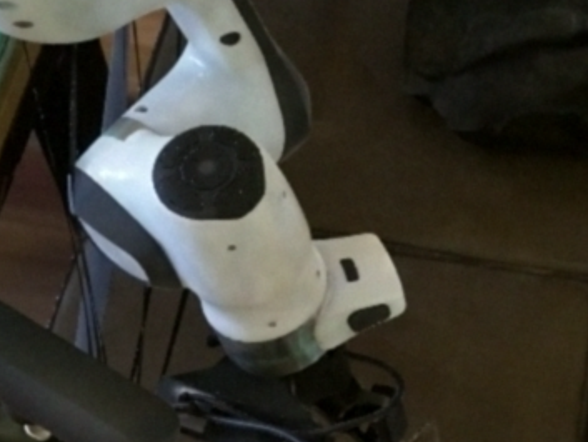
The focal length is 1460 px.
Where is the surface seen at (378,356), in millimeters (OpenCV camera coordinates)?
(87, 139, 1493)

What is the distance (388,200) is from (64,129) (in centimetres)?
36.4

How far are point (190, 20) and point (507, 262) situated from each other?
73.6 centimetres

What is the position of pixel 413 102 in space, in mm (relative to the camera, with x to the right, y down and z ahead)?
(136, -135, 1662)

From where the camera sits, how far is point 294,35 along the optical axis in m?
1.71

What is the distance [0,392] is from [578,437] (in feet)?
2.89

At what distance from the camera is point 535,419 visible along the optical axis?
147.2cm

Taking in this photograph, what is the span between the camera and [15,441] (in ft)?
2.63

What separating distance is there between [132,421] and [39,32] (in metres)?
0.23

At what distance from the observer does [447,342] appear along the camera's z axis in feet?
4.94

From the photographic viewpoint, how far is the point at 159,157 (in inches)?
35.82

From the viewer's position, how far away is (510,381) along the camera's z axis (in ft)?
4.89

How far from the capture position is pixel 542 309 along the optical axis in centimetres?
154.0

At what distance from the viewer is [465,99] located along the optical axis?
154.9 cm
